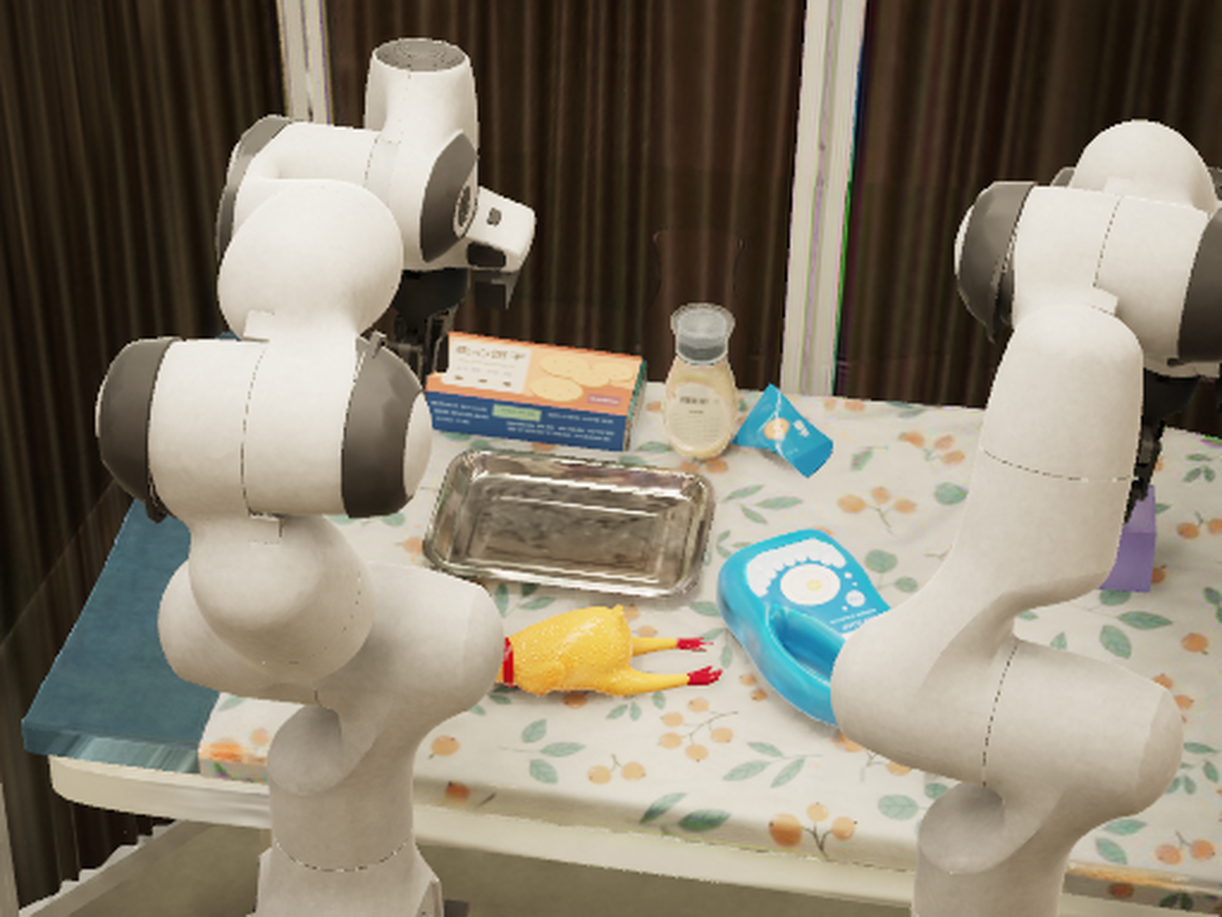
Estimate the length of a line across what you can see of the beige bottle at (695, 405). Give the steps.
Actual size ≈ 7.1 cm
Edges: (661, 405), (737, 405)
Size in the image = 737 - 661 = 76 px
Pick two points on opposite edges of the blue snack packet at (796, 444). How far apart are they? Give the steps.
Actual size ≈ 8.9 cm
Edges: (749, 413), (824, 463)
Size in the image = √((824 - 749)² + (463 - 413)²) = 90 px
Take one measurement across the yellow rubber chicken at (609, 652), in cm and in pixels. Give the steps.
Actual size ≈ 7.4 cm
Edges: (609, 609), (609, 694)
Size in the image = 694 - 609 = 85 px
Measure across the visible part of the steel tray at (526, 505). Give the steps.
Actual size ≈ 25.6 cm
Edges: (434, 505), (708, 538)
Size in the image = √((708 - 434)² + (538 - 505)²) = 276 px
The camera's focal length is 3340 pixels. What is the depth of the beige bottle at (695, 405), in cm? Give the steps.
Distance from the camera = focal length × actual size / size in the image = 3340 × 7.1 / 76 = 312.0 cm
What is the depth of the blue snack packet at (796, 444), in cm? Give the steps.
Distance from the camera = focal length × actual size / size in the image = 3340 × 8.9 / 90 = 330.3 cm
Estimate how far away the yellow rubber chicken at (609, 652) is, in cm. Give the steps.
Distance from the camera = focal length × actual size / size in the image = 3340 × 7.4 / 85 = 290.8 cm
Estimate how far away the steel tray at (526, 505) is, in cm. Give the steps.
Distance from the camera = focal length × actual size / size in the image = 3340 × 25.6 / 276 = 309.8 cm
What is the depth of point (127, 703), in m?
2.907
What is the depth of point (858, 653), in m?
2.398
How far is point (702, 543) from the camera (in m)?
3.057
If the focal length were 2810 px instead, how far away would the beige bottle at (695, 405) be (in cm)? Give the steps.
Distance from the camera = focal length × actual size / size in the image = 2810 × 7.1 / 76 = 262.5 cm
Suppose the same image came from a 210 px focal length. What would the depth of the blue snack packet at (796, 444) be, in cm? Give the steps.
Distance from the camera = focal length × actual size / size in the image = 210 × 8.9 / 90 = 20.8 cm
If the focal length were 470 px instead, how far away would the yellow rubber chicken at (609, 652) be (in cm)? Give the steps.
Distance from the camera = focal length × actual size / size in the image = 470 × 7.4 / 85 = 40.9 cm
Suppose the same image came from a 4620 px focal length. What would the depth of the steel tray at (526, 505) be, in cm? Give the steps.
Distance from the camera = focal length × actual size / size in the image = 4620 × 25.6 / 276 = 428.5 cm
